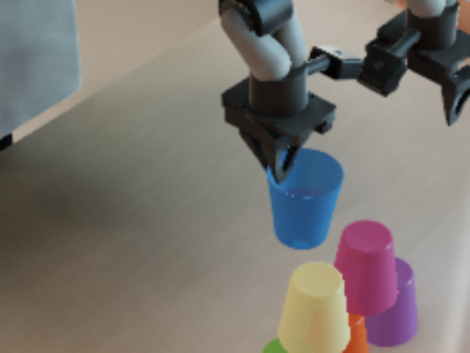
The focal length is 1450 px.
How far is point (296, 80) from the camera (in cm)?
139.9
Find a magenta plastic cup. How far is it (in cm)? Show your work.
Position in the image: (369, 274)
Opposite edges: (360, 219), (370, 316)
Size in pixels = sqrt((370 - 360)^2 + (316 - 219)^2) = 98 px
True size: about 10.7 cm
Depth = focal length * true size / size in pixels = 1450 * 10.7 / 98 = 158.3 cm
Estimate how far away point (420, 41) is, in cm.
158.5
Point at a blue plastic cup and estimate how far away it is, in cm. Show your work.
Position in the image: (302, 230)
Opposite edges: (305, 148), (305, 249)
Size in pixels = 249 - 148 = 101 px
True size: about 10.4 cm
Depth = focal length * true size / size in pixels = 1450 * 10.4 / 101 = 149.3 cm
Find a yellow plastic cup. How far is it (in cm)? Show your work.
Position in the image: (300, 327)
Opposite edges: (284, 311), (345, 311)
Size in pixels = 345 - 284 = 61 px
True size: about 6.5 cm
Depth = focal length * true size / size in pixels = 1450 * 6.5 / 61 = 154.5 cm
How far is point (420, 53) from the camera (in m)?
1.59
